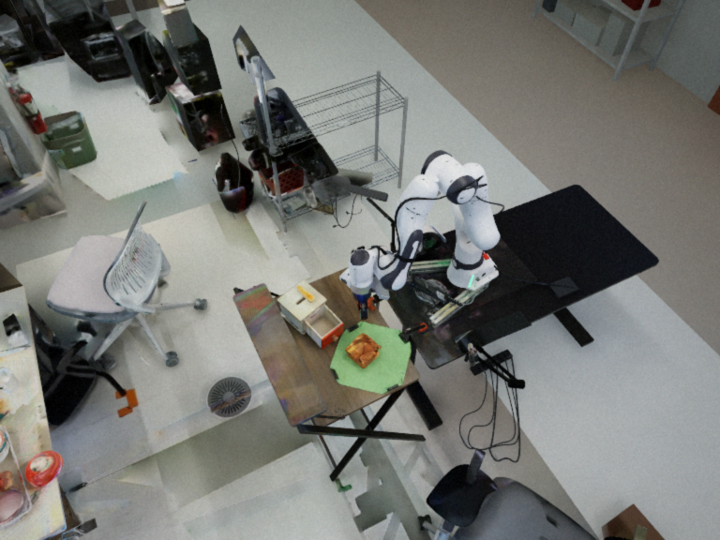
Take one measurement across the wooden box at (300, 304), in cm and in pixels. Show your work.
Actual span ≈ 18.1 cm
Edge pixels: (287, 320), (314, 289)
Span in the image = sqrt((314 - 287)^2 + (320 - 289)^2) = 41 px
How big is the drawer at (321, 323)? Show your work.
Actual span ≈ 15.1 cm
Edge pixels: (311, 313), (336, 340)
Span in the image = sqrt((336 - 311)^2 + (340 - 313)^2) = 37 px
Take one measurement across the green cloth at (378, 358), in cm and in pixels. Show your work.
Actual span ≈ 29.5 cm
Edge pixels: (336, 349), (407, 365)
Span in the image = sqrt((407 - 336)^2 + (365 - 349)^2) = 73 px
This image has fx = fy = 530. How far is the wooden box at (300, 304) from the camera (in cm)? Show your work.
Depth = focal length * actual span / span in the image = 530 * 18.1 / 41 = 234.0 cm
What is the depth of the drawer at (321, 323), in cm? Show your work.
Depth = focal length * actual span / span in the image = 530 * 15.1 / 37 = 216.3 cm
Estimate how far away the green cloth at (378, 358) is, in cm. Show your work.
Depth = focal length * actual span / span in the image = 530 * 29.5 / 73 = 214.2 cm
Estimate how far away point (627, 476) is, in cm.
257.2
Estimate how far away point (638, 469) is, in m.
2.595
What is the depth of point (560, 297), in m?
2.314
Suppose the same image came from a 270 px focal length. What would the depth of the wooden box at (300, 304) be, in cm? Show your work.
Depth = focal length * actual span / span in the image = 270 * 18.1 / 41 = 119.2 cm
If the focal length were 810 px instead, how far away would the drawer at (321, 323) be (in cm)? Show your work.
Depth = focal length * actual span / span in the image = 810 * 15.1 / 37 = 330.6 cm
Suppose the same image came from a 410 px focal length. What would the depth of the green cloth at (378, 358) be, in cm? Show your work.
Depth = focal length * actual span / span in the image = 410 * 29.5 / 73 = 165.7 cm
